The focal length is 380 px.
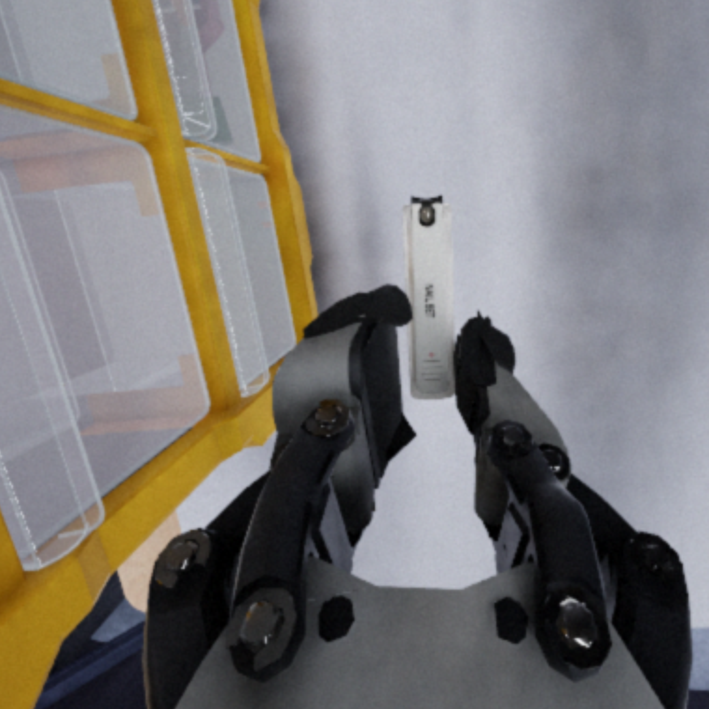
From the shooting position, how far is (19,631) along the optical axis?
0.110 m

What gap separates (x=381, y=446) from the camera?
119 mm

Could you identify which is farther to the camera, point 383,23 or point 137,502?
point 383,23

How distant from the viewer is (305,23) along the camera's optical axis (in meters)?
0.230

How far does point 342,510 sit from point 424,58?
26.1 centimetres

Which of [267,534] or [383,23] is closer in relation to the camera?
[267,534]

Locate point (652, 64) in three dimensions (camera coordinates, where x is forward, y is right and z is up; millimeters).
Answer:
(178, 188, 183)

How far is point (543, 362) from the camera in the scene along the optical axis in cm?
26.1

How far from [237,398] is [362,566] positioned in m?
0.238

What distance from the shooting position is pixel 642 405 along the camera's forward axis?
9.88 inches

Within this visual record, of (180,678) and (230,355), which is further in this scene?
(230,355)

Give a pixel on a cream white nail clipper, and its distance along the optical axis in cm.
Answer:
(431,347), 12.1 cm

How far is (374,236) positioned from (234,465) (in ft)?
0.737

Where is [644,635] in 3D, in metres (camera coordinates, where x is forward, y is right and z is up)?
(0.058, 0.048, -0.044)

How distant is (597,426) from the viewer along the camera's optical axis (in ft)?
0.871

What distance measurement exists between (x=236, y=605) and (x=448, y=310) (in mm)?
89

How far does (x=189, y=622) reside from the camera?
74mm

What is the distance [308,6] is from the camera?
8.88 inches
